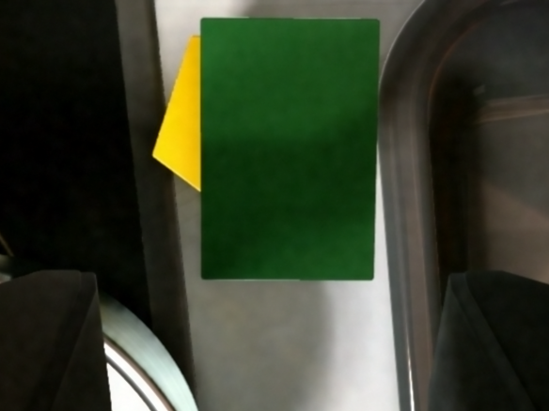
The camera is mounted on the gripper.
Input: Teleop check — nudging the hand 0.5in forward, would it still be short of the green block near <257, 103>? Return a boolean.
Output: true
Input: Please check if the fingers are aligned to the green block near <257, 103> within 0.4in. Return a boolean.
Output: false
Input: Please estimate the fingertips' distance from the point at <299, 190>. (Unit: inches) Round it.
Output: 1in
